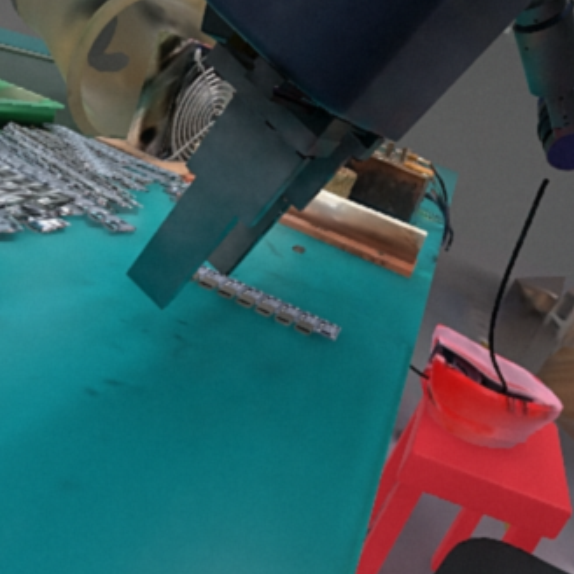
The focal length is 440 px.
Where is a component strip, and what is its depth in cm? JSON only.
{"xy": [284, 310], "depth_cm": 22.9}
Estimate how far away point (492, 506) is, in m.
0.636
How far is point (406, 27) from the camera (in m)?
0.091
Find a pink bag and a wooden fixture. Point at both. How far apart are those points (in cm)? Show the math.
Pink bag: at (469, 424), depth ≈ 67.2 cm
Wooden fixture: at (391, 247), depth ≈ 38.8 cm
Difference across the image ≈ 30.5 cm
Depth difference = 67.2 − 38.8 = 28.4 cm
Distance = √(difference across the image² + depth difference²) = √(30.5² + 28.4²) = 41.7 cm
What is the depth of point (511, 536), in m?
0.688
